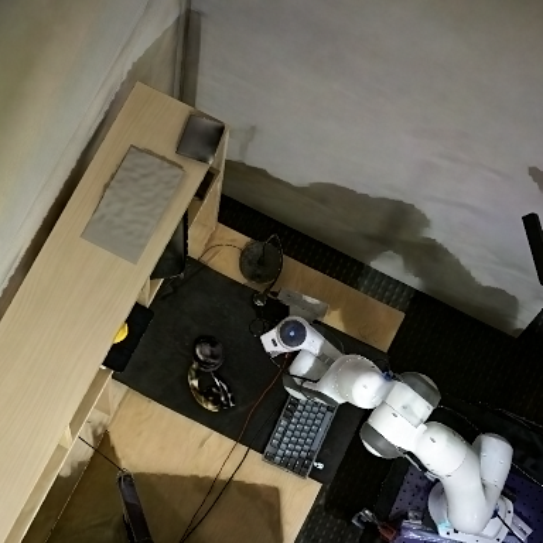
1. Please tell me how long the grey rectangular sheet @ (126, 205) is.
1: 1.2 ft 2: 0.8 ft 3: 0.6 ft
2
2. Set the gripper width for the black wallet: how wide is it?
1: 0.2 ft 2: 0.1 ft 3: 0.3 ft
3
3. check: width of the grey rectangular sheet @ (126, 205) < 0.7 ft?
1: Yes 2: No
1
